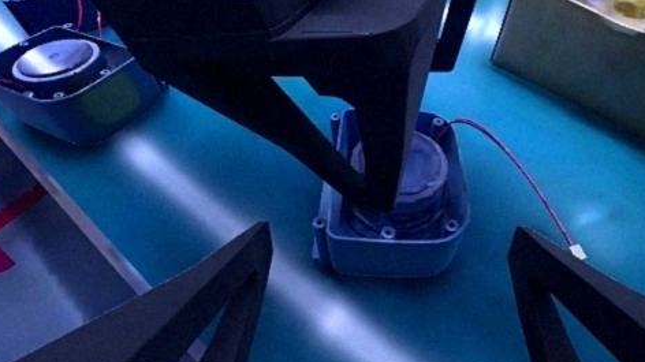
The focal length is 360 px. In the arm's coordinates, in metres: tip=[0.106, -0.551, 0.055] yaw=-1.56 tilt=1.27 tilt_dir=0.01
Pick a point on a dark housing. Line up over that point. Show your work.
Dark housing: pixel (353, 243)
Spot straight below the gripper: (383, 304)
Error right in the image ≈ -0.014 m
Error up in the image ≈ 0.011 m
Image right, in the arm's axes = (cos(yaw), sin(yaw)) = (cos(-1.56), sin(-1.56)) = (0.011, -1.000)
Image up, in the arm's axes = (-sin(yaw), cos(yaw)) = (1.000, 0.011)
Move = error right · image right + error up · image up = -0.014 · (0.011, -1.000) + 0.011 · (1.000, 0.011) = (0.011, 0.014) m
New position = tip + move = (0.106, -0.551) + (0.011, 0.014) = (0.117, -0.537) m
Distance to move = √(0.011² + 0.014²) = 0.018 m
Already lined up (within 0.02 m)? 0.018 < 0.02, so yes
